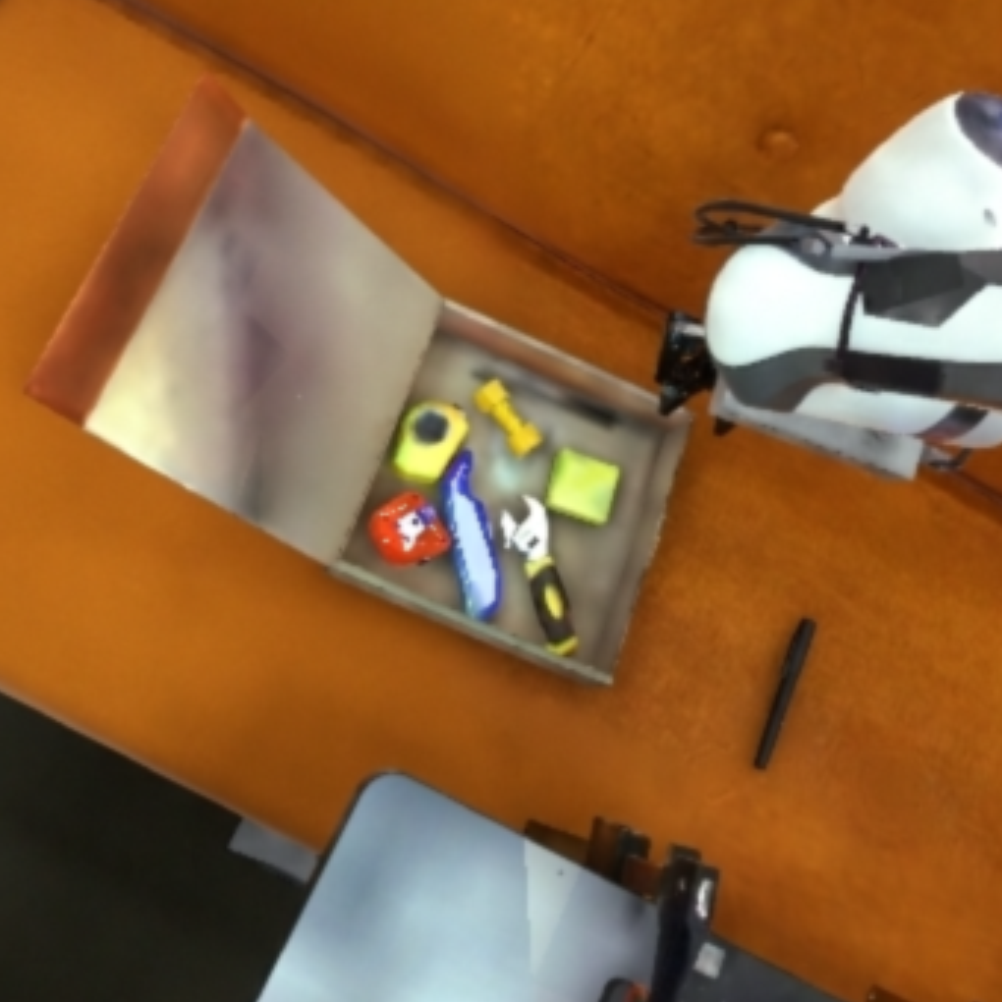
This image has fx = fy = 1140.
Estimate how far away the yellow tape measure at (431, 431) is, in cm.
96.6
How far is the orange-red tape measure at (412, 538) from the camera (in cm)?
93.1
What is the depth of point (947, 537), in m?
1.07
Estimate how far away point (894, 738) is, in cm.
99.4
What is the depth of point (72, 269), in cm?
94.9
